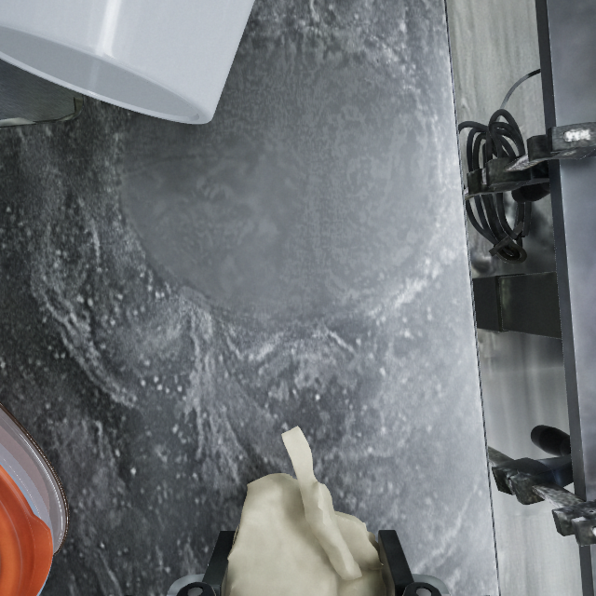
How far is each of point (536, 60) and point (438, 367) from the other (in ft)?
3.809

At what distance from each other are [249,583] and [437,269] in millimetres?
154

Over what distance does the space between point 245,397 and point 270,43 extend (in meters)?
0.171

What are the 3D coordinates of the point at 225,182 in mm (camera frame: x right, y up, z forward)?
(-35, 55, 221)

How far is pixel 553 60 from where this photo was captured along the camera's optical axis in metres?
0.345

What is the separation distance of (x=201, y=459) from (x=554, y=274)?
443 mm

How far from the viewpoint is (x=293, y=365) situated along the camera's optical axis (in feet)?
0.724

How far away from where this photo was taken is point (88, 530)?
22.0cm

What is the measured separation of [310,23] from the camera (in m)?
0.221

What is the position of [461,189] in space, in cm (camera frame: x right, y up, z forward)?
(7.9, 5.2, 22.1)

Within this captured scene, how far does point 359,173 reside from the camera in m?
0.221

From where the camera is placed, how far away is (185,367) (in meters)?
0.221

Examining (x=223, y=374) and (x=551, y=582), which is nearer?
(x=223, y=374)

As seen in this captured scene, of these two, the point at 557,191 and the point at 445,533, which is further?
the point at 557,191

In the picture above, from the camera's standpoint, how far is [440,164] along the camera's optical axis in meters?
0.221

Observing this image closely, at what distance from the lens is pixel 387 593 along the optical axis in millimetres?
169

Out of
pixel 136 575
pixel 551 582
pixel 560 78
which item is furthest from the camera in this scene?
pixel 551 582

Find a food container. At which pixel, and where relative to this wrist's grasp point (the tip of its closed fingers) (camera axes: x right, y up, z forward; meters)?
(26,471), offset (-0.108, 0.040, -0.020)

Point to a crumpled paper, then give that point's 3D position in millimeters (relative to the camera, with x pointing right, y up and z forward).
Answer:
[291, 510], at (-3, -84, 182)
